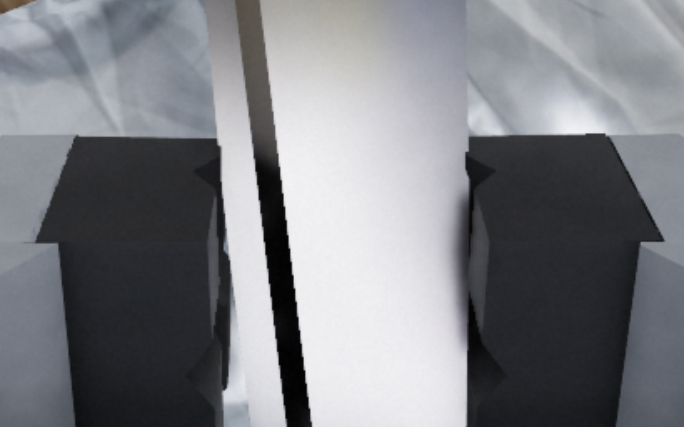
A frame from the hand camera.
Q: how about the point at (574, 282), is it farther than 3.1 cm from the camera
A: yes
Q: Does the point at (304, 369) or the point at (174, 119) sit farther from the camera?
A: the point at (174, 119)
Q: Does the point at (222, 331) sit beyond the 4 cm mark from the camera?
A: yes
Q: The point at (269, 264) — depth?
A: 8.0 cm
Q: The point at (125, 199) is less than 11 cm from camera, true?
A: yes
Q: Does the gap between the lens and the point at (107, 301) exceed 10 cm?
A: no
